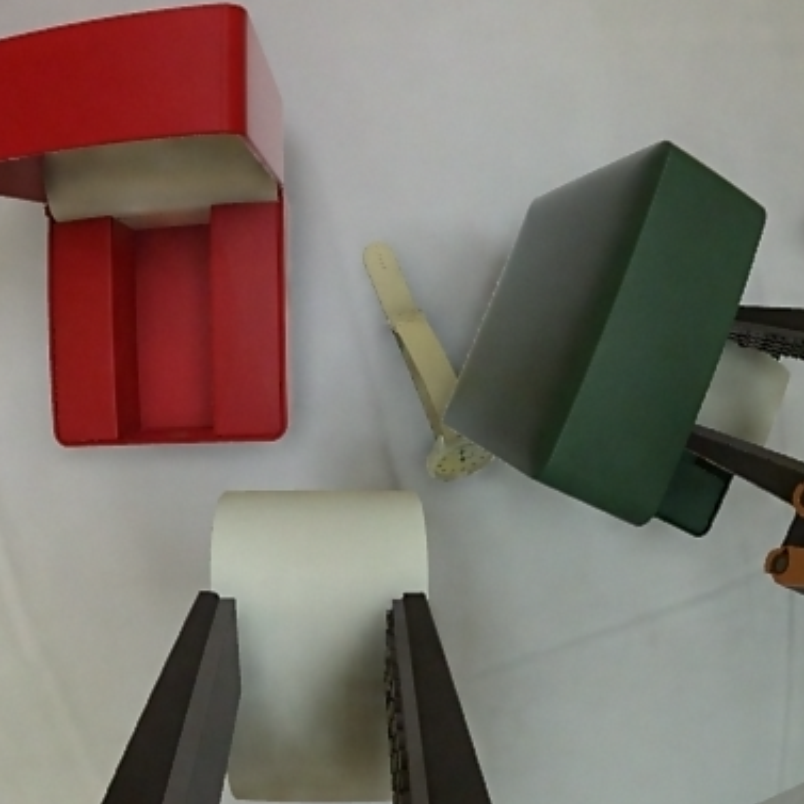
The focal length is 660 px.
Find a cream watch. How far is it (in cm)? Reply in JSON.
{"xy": [431, 363], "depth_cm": 26.7}
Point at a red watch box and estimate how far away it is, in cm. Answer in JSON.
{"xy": [161, 254], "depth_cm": 28.0}
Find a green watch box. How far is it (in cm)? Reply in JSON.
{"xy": [572, 308], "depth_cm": 16.5}
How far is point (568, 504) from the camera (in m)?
0.313
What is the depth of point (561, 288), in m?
0.176
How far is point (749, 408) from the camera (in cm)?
20.5
